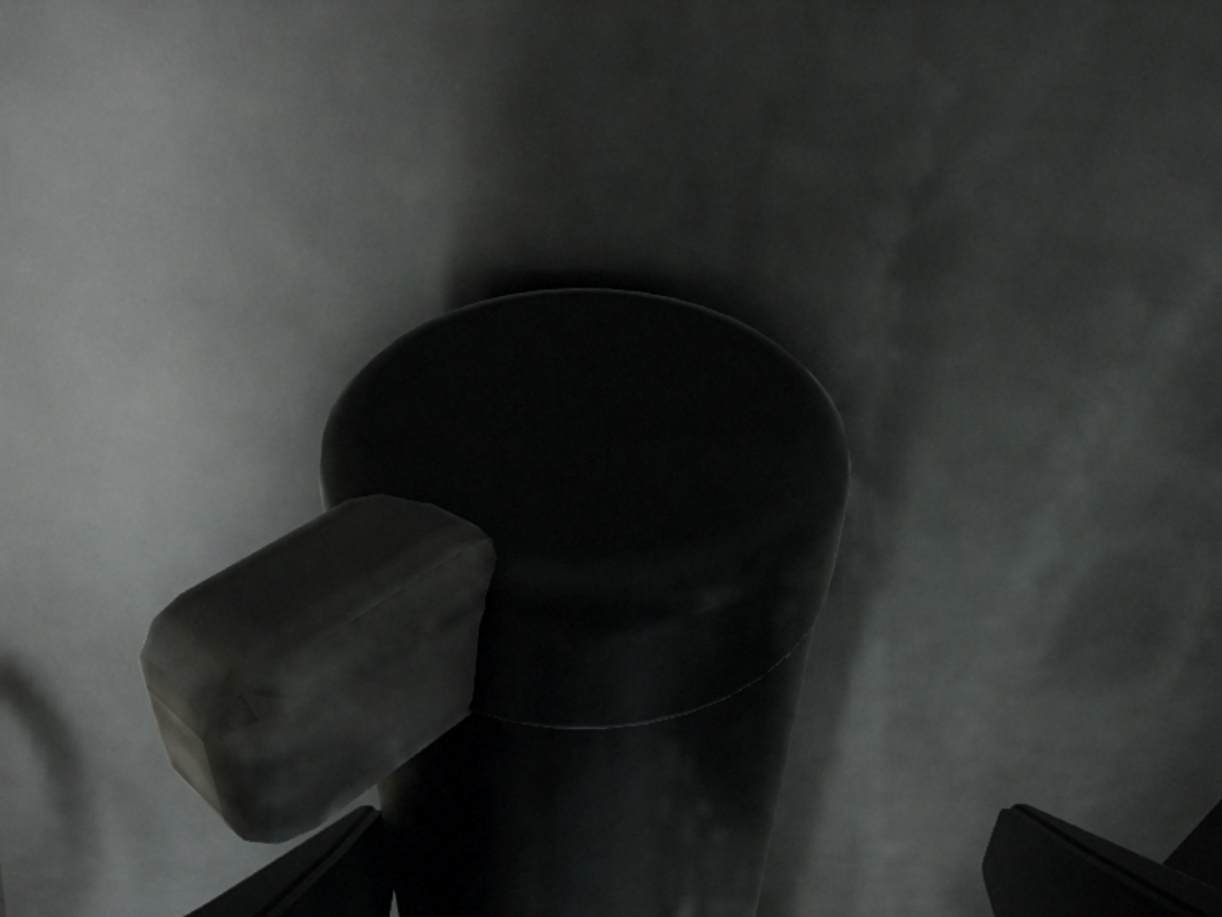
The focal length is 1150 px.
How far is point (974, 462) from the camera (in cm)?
12.0
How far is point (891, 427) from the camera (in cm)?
11.7
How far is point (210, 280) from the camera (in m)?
0.103
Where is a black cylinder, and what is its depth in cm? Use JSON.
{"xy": [435, 631], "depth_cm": 7.2}
